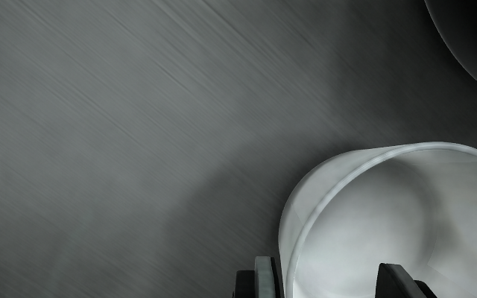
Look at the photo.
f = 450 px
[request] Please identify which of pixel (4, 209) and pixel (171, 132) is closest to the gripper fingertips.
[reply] Pixel (171, 132).
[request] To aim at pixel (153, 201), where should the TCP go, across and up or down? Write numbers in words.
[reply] Seventy-nine millimetres left and four millimetres up.
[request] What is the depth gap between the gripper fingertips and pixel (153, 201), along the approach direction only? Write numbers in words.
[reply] Ninety millimetres.
